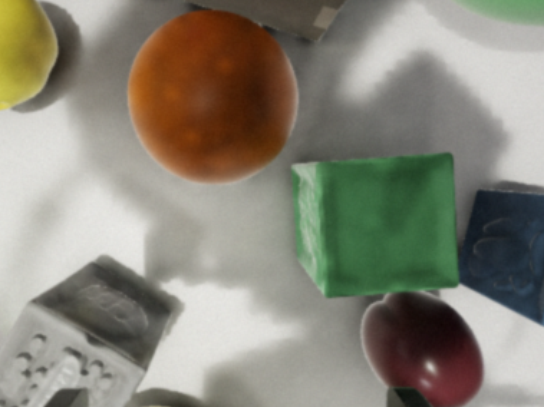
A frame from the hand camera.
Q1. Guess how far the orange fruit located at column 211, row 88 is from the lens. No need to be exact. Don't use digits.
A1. ten centimetres

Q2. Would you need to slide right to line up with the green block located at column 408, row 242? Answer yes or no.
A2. yes

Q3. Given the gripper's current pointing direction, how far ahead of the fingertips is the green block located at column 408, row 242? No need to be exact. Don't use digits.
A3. four centimetres

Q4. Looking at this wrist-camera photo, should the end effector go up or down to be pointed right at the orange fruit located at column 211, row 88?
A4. up

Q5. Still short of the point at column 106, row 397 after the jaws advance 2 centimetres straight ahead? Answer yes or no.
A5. yes

